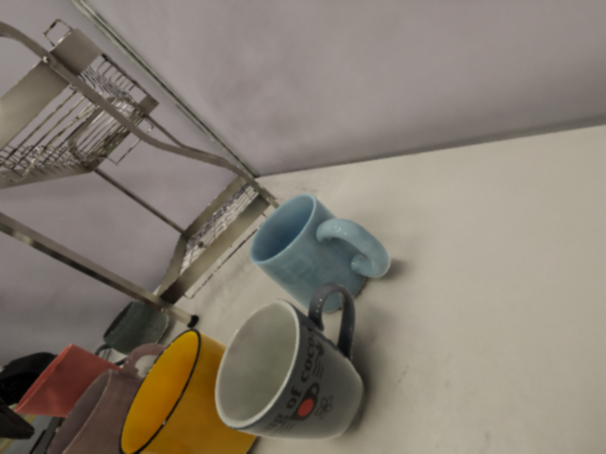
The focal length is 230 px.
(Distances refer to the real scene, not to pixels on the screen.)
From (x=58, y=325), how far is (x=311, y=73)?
1.064 metres

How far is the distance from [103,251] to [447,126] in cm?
101.4

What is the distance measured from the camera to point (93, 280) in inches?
30.58

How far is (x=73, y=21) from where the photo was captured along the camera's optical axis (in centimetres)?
67.2

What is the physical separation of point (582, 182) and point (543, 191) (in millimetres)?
20

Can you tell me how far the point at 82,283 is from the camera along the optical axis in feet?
2.507

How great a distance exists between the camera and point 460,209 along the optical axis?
0.216m

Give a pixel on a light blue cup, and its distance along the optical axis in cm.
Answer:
(327, 246), 20.4 cm

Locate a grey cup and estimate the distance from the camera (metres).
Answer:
[297, 401], 0.114 metres

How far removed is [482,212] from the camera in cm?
20.0

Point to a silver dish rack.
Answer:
[47, 73]

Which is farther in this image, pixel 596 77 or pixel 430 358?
pixel 596 77

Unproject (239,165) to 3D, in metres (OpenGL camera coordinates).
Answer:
(-0.265, 0.254, -0.951)

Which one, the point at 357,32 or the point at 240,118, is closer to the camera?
the point at 357,32

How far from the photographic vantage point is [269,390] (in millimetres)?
165

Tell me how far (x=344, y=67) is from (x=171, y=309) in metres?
0.474

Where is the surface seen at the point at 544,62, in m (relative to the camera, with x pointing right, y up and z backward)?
(0.212, 0.144, -0.201)

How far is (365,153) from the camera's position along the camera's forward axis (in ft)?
1.464

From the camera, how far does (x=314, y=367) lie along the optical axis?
12.3cm

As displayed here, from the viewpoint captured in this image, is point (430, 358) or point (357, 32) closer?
point (430, 358)
